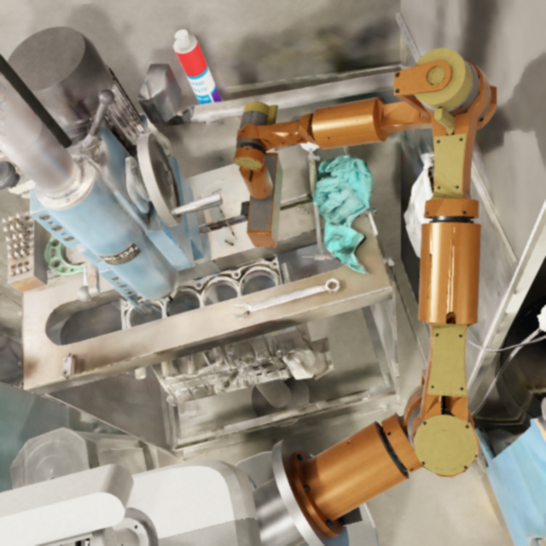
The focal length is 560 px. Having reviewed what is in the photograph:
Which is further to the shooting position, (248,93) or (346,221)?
(248,93)

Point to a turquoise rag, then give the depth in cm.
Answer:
(338, 177), 121.9 cm

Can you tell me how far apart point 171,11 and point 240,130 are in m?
0.39

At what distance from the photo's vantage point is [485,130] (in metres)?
0.88

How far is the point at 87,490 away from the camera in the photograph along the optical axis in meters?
0.55

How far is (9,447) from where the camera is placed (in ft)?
6.02

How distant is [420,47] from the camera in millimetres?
1108

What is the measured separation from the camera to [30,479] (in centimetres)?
169.7

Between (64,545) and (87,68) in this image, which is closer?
(64,545)

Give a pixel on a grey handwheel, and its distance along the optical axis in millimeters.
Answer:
(173,212), 940 millimeters

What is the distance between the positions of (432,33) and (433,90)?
49.2 cm

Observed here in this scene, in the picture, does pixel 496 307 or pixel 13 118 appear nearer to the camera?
pixel 13 118

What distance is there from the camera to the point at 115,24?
3.586ft

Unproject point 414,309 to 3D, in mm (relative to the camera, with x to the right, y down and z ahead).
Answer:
(528, 136, 2097)

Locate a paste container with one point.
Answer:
(185,43)

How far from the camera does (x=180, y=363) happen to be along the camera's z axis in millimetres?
1407

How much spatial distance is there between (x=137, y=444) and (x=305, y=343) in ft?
2.99

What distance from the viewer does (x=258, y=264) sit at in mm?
1296

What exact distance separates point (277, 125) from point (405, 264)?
1390mm

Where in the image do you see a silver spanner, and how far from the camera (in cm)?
(252, 308), 117.3 cm

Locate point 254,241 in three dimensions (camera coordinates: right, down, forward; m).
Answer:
(-0.034, -0.059, 1.027)
